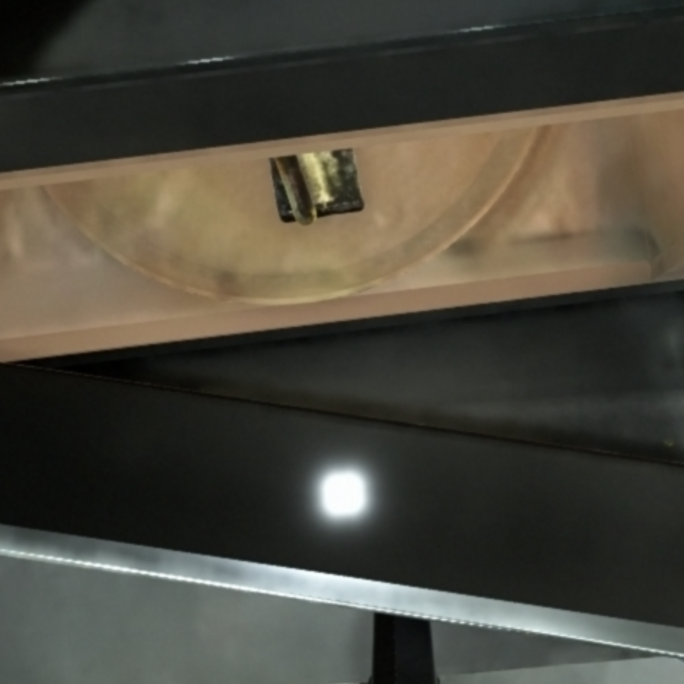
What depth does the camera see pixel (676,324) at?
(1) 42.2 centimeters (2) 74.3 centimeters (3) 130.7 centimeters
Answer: 1
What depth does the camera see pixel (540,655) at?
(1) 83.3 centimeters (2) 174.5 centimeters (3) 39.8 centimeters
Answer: 3
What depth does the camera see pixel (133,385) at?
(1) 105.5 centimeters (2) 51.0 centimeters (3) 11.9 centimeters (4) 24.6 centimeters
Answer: 3
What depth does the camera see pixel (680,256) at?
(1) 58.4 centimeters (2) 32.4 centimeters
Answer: 2
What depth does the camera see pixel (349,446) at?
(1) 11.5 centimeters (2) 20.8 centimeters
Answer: 1
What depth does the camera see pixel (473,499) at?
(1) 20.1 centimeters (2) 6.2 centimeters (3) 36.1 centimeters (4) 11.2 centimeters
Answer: 4
